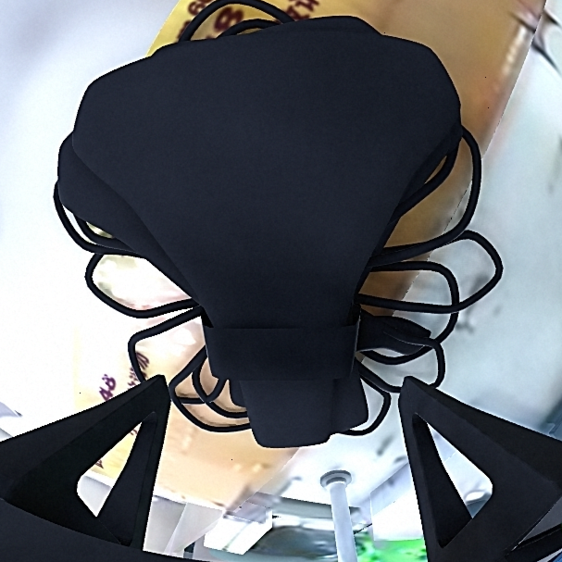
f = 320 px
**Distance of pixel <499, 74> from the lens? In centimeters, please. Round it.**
12 cm.

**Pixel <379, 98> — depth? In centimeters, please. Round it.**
10 cm.

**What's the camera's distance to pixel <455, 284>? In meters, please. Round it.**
0.16 m.

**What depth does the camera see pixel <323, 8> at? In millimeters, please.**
116 mm.

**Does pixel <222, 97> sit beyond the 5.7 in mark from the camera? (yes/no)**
No.

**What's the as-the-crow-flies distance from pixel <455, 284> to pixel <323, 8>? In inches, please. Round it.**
6 in.

